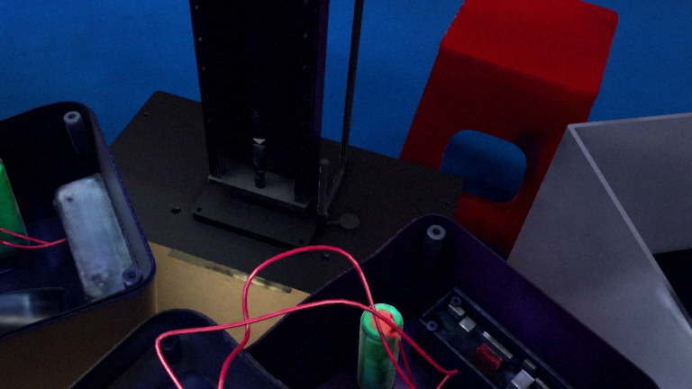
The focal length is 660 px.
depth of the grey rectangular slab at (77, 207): 38 centimetres
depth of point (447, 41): 108 centimetres
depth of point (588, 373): 32 centimetres
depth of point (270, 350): 30 centimetres
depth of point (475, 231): 130 centimetres
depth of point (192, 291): 40 centimetres
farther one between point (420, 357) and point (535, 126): point (535, 126)
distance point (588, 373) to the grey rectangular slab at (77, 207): 29 centimetres
